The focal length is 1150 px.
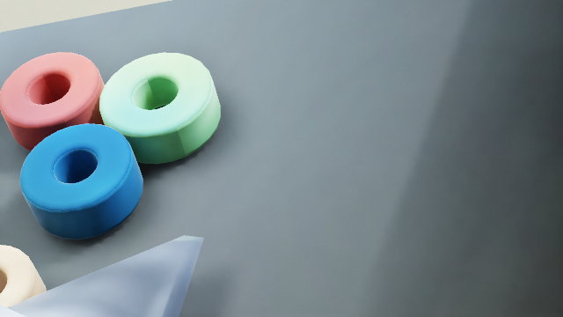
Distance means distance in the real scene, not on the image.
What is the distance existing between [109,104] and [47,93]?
0.03 meters

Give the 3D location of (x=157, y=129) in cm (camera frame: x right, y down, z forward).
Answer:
(-3.9, -0.9, 35.7)

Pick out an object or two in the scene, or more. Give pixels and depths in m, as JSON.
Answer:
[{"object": "light green ring", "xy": [149, 143], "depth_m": 0.360}, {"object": "blue ring", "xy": [57, 164], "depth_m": 0.356}]

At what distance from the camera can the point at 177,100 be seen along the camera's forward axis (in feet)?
1.20

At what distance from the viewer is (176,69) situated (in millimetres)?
374

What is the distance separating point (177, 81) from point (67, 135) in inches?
1.55

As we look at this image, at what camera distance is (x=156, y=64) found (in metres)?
0.38

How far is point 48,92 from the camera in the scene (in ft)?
1.28

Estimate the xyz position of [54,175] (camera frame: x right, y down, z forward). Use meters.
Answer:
(-0.070, 0.005, 0.353)

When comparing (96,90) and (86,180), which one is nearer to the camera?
(86,180)

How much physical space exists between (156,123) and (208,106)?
18 mm

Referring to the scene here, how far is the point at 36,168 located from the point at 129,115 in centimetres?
3.4

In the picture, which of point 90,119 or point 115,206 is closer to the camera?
point 115,206

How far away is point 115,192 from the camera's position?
345mm

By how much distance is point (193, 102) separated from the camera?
0.36 meters

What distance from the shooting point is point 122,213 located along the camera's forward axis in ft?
1.15

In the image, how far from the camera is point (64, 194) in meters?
0.34
